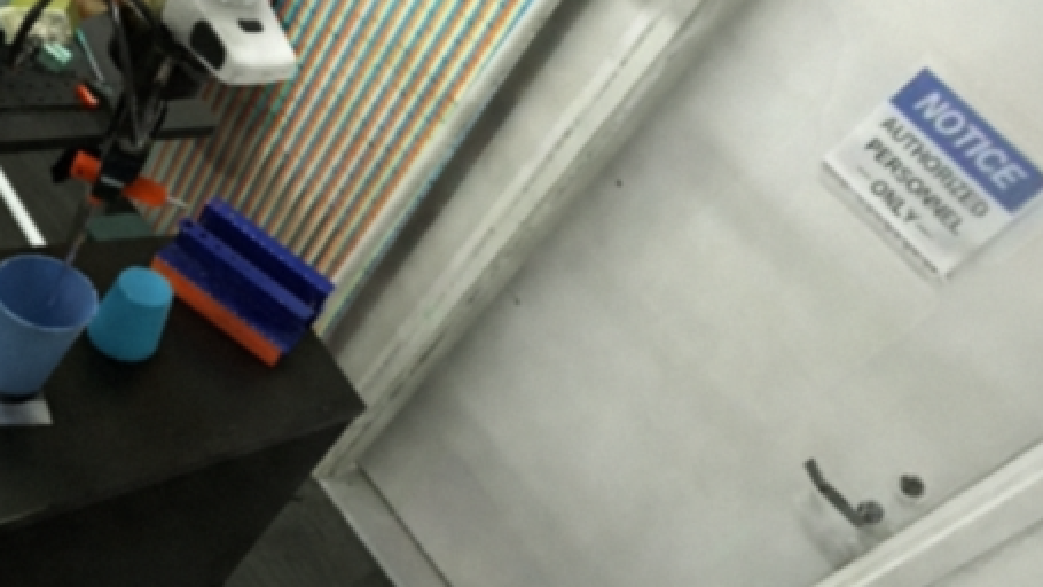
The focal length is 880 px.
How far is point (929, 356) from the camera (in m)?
1.51
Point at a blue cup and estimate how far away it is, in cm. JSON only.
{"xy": [33, 331], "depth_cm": 77.3}
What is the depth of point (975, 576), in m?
1.43
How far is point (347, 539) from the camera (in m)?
2.22
